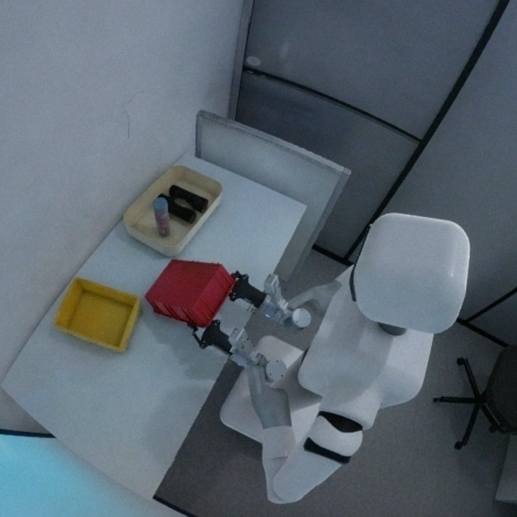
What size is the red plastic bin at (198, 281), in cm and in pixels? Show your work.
Physical size ≈ 19.6 cm
Edges: (171, 318), (208, 263)
Apparent size = √((208 - 171)² + (318 - 263)²) = 66 px
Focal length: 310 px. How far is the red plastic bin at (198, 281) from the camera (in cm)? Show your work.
Depth = focal length × physical size / apparent size = 310 × 19.6 / 66 = 92.1 cm
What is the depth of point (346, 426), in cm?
43.8
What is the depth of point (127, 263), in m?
1.015
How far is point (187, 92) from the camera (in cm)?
108.6
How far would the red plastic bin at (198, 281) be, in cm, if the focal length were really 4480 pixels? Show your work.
Depth = focal length × physical size / apparent size = 4480 × 19.6 / 66 = 1330.4 cm
